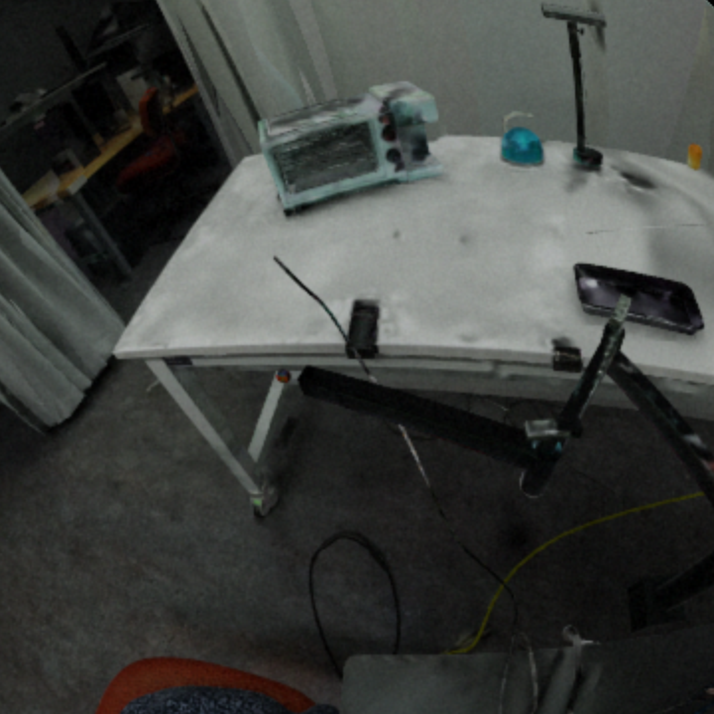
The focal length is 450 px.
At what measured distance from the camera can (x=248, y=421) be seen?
166.3 centimetres

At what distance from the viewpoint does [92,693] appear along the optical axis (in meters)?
0.963

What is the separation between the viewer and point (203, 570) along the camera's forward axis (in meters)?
1.260

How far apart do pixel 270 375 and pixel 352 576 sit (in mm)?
901

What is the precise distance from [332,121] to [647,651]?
109.2 cm

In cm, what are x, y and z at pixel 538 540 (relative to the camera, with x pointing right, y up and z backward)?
(56.2, -49.9, -118.4)

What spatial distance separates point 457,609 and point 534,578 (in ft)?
0.806

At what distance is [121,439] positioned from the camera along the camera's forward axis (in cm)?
172.3

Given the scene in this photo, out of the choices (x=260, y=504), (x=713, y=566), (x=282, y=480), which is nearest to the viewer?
(x=713, y=566)

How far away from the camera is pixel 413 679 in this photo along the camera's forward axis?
403 mm

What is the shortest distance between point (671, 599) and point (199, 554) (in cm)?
134.9

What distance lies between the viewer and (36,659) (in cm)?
104.4

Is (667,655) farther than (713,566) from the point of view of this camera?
Yes

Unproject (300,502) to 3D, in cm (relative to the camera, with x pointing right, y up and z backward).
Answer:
(-17.8, -47.2, -138.9)

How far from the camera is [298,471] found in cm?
147.5

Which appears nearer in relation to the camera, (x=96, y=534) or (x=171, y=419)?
(x=96, y=534)

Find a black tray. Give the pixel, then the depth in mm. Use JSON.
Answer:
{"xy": [665, 298], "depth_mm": 690}

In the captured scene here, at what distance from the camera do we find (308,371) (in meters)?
0.387

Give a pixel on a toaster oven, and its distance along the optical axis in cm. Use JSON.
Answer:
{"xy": [381, 151], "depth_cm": 99.5}
